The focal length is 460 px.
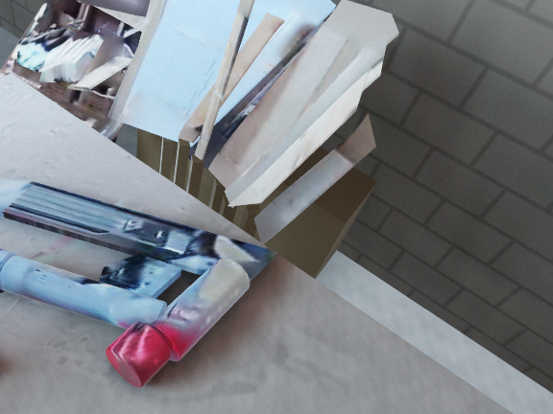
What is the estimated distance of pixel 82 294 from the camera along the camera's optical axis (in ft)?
1.892

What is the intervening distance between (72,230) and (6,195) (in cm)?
11.9

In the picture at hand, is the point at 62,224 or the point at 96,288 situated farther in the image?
the point at 62,224

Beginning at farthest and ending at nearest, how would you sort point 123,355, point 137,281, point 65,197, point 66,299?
point 65,197, point 137,281, point 66,299, point 123,355

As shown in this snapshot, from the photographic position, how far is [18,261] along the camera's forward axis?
0.584 meters

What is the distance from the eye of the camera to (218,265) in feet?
2.148

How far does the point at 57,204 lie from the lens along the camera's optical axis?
0.685m

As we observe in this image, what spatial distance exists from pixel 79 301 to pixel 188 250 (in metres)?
0.174

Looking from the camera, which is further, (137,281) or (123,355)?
(137,281)

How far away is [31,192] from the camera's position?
0.689 m

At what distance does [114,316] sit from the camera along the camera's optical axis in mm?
578

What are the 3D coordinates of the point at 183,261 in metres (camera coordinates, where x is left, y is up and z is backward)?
(0.140, -0.081, -0.674)

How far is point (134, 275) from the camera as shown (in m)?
0.631

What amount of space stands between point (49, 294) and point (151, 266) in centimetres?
13.6

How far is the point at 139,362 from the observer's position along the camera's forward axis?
53.3 centimetres

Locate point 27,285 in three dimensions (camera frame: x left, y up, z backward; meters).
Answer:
(0.321, -0.101, -0.572)

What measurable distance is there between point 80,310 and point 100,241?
0.386ft
